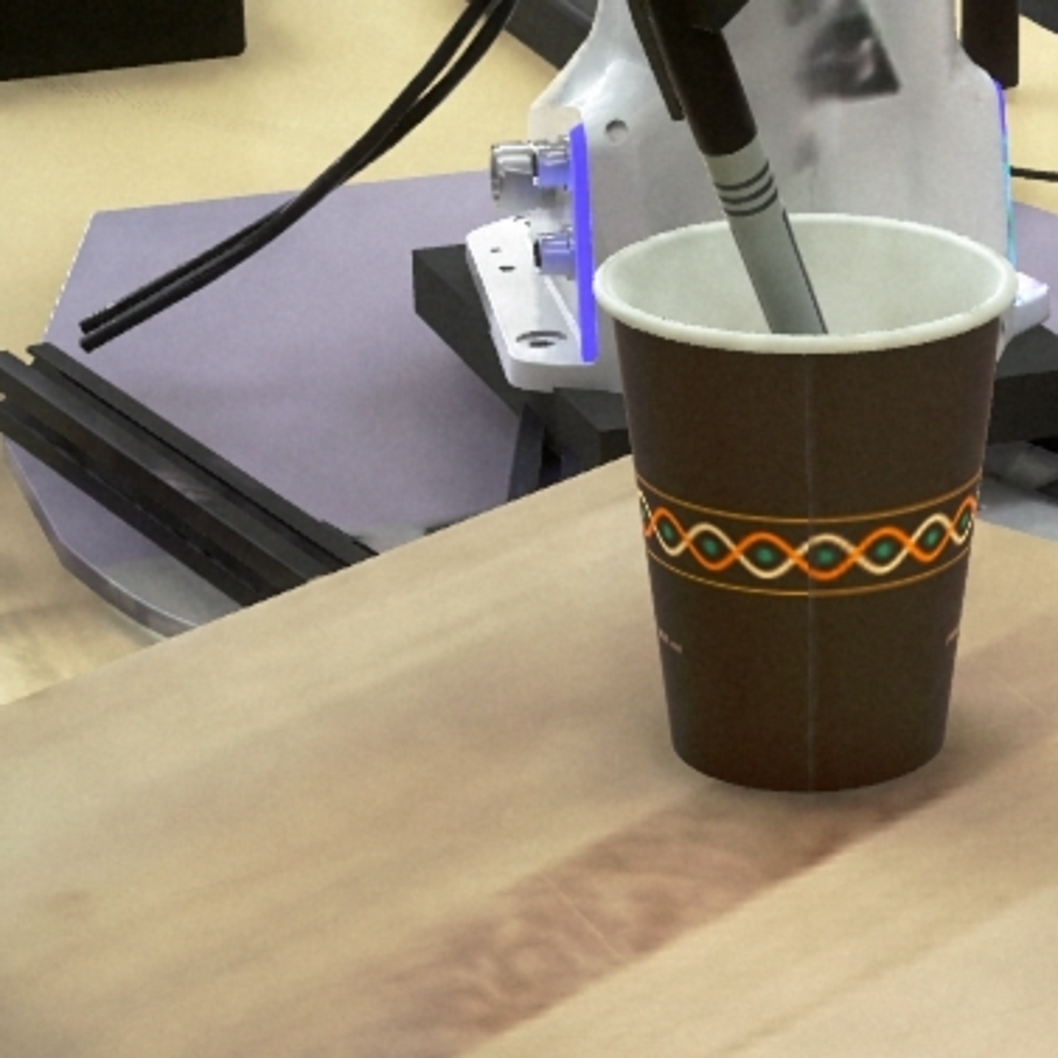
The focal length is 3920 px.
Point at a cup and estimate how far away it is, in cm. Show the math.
Location: (767, 582)
Edges: (643, 529), (981, 471)
Size in the image = √((981 - 643)² + (529 - 471)²) = 343 px
Physical size ≈ 7.3 cm
Distance = focal length · physical size / size in the image = 3920 · 7.3 / 343 = 83.4 cm
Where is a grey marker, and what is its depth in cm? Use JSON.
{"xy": [801, 307], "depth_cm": 82.0}
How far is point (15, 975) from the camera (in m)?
0.76
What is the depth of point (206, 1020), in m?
0.75
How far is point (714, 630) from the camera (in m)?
0.83
